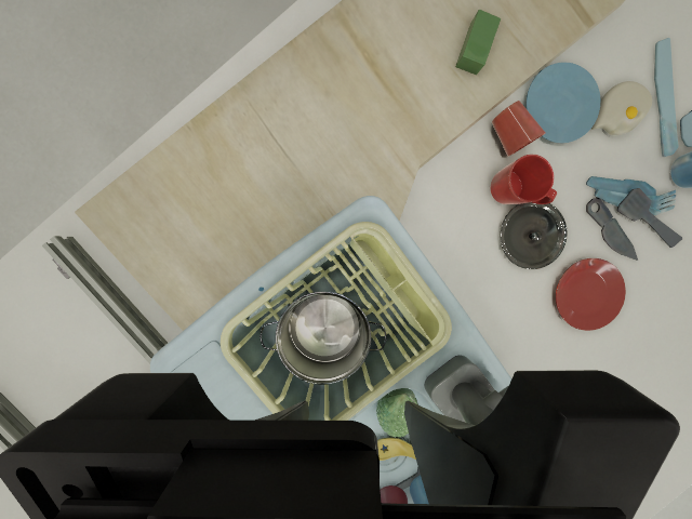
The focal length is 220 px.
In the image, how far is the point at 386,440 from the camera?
0.28 meters

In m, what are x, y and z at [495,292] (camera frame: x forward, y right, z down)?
(0.312, 0.216, 0.047)

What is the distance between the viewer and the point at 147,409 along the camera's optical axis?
40 mm

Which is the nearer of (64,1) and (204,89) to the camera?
(204,89)

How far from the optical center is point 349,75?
274 millimetres

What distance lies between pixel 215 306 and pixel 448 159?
1.090 ft

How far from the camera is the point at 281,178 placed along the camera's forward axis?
277mm

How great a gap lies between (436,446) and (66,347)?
0.46 metres

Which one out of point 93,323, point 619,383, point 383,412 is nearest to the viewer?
point 619,383

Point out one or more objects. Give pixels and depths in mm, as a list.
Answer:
- blue plate [567, 106]: 299 mm
- blue toy knife [625, 187]: 310 mm
- red mug [529, 174]: 288 mm
- red plate [598, 283]: 315 mm
- yellow dish rack [395, 277]: 224 mm
- light blue utensil [666, 112]: 305 mm

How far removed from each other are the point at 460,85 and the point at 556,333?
37.4 centimetres

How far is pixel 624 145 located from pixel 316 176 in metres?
0.44

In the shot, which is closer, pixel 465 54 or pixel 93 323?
pixel 465 54

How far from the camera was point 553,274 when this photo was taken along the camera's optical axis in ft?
1.03

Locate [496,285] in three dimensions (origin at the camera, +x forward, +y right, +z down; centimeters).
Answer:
(31.1, 21.7, 3.8)

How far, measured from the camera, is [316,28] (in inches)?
10.60

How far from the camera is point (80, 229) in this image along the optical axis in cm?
28.0

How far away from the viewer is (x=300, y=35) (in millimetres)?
269
